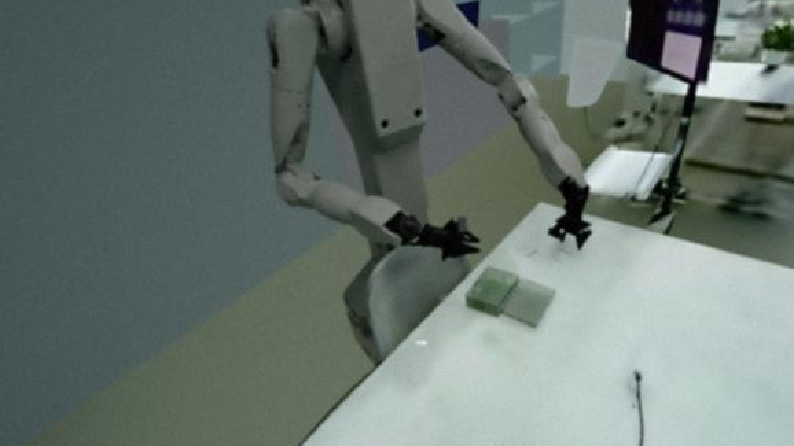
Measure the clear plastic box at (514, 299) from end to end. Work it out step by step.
Actual size ≈ 23.9 cm
Endpoints: (472, 284), (545, 310)
Size in pixels = √((545 − 472)² + (310 − 284)²) = 77 px
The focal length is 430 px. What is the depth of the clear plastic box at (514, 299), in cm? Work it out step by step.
Depth = focal length × actual size / size in pixels = 430 × 23.9 / 77 = 133.5 cm
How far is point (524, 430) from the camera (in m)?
1.008
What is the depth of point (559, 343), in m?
1.200
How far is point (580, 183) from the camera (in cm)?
134.5
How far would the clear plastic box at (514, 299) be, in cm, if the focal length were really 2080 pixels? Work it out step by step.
Depth = focal length × actual size / size in pixels = 2080 × 23.9 / 77 = 645.6 cm
